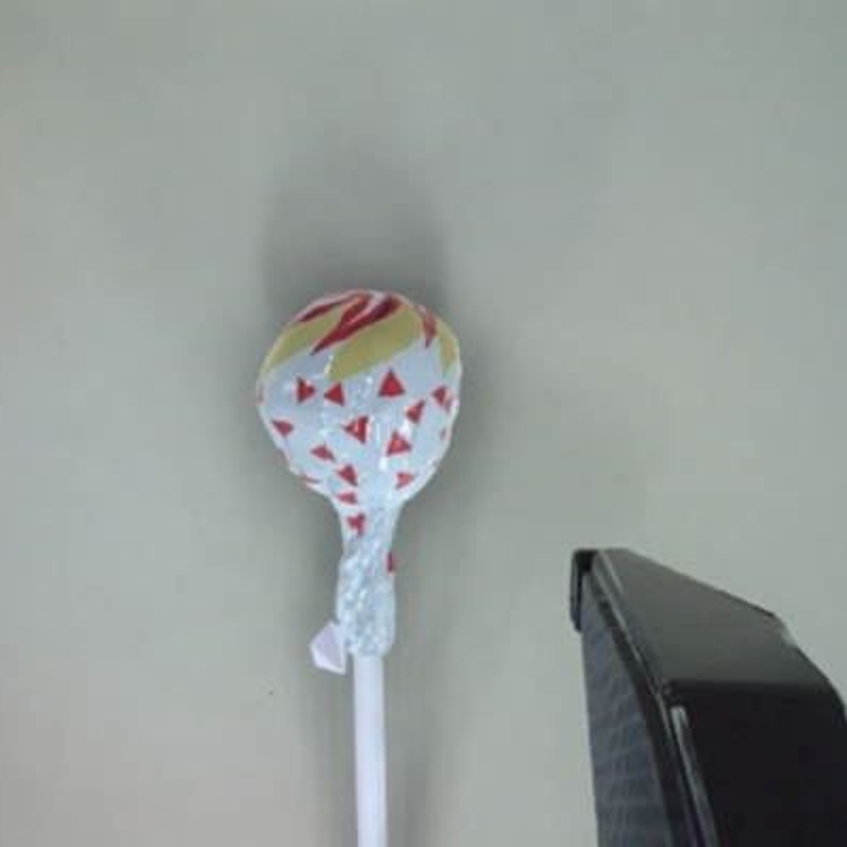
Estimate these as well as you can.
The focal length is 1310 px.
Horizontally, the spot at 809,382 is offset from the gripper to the right.
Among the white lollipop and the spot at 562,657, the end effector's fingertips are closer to the white lollipop.
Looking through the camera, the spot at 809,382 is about 17.4 cm away.
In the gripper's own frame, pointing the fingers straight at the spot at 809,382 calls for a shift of 6.0 cm right and 2.8 cm down.
